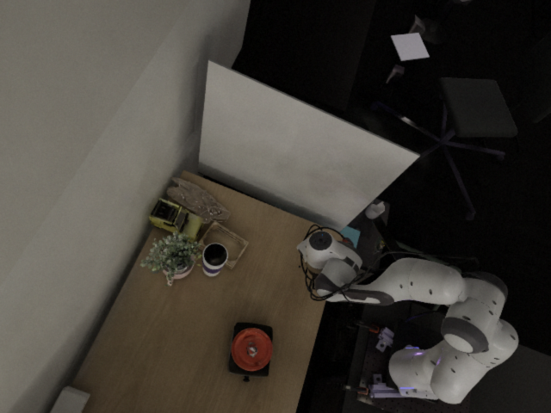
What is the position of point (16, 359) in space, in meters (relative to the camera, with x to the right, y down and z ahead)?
(-0.574, 0.339, 0.926)

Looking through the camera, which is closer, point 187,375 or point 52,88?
point 52,88

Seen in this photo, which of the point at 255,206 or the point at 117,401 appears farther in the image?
the point at 255,206

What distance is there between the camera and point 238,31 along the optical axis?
1939 millimetres

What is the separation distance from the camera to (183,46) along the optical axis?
122.2 centimetres

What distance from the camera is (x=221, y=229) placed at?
1644 millimetres

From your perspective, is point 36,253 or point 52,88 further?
point 36,253

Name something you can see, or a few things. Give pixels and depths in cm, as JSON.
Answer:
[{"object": "green potted plant", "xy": [182, 254], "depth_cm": 146.9}, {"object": "red plate", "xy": [253, 365], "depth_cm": 140.9}, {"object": "black box", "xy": [239, 326], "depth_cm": 147.4}]

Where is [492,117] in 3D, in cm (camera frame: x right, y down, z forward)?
(142.6, -58.7, 274.9)

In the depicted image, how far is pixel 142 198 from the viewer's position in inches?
56.25

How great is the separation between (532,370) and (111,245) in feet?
5.818

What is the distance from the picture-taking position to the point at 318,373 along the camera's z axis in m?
2.237

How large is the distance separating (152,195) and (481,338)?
1.158m

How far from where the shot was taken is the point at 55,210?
0.828 m

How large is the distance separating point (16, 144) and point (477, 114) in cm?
275.8

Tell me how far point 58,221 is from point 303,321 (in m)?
1.011

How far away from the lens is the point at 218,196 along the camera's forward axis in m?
1.738

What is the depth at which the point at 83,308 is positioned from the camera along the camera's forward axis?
1257mm
